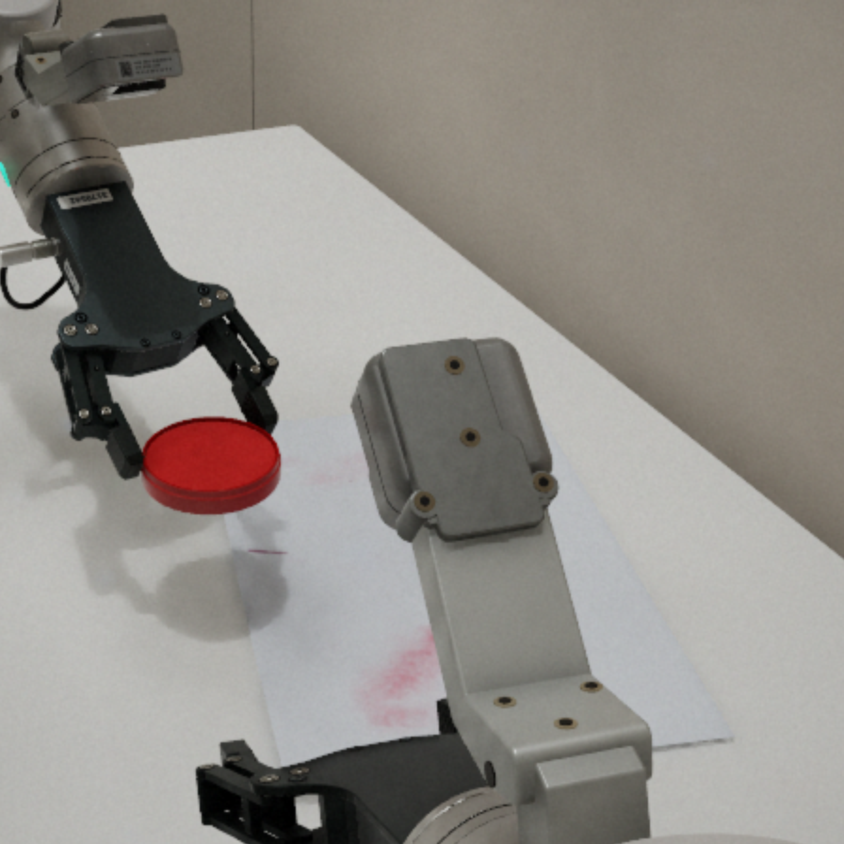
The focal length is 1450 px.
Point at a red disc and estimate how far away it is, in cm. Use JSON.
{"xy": [228, 470], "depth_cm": 65.7}
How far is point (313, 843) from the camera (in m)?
0.436
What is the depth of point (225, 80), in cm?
145.3
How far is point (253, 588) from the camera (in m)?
0.722
